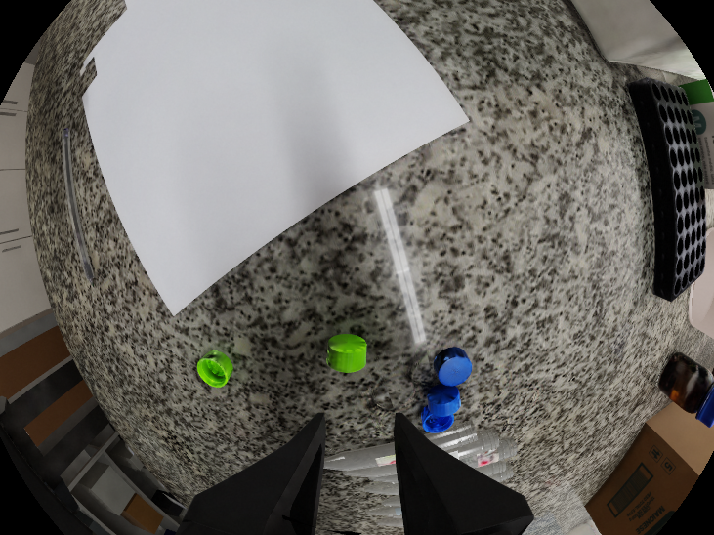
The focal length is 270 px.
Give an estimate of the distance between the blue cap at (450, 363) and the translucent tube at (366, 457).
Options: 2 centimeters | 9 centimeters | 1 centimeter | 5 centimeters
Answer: 9 centimeters
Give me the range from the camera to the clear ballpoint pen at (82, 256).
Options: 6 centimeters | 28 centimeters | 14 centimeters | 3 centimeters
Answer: 14 centimeters
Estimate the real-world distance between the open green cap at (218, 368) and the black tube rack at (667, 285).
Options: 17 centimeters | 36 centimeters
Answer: 36 centimeters
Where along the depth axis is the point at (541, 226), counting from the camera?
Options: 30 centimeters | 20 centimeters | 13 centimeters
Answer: 13 centimeters
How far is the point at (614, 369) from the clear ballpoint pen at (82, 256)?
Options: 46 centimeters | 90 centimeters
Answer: 46 centimeters
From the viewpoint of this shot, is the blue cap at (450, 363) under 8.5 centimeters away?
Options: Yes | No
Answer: No
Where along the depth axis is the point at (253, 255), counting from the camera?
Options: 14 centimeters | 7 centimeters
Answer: 14 centimeters
